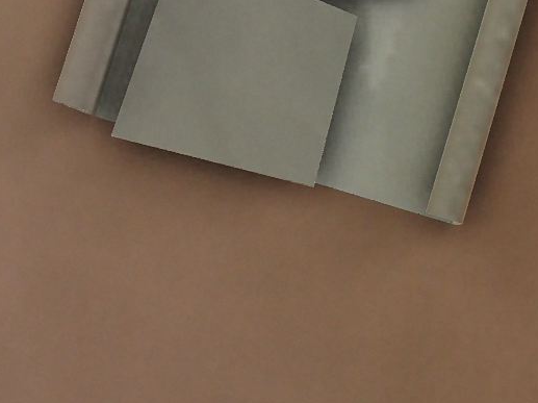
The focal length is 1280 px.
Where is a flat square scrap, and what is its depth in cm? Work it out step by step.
Location: (207, 82)
Endpoints: (144, 39), (338, 90)
Apparent size = √((338 − 144)² + (90 − 39)²) = 201 px
Actual size ≈ 2.5 cm
Depth = focal length × actual size ÷ apparent size = 1280 × 2.5 ÷ 201 = 15.9 cm
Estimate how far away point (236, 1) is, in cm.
16.1
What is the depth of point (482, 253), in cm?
16.6
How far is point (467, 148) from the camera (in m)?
0.15
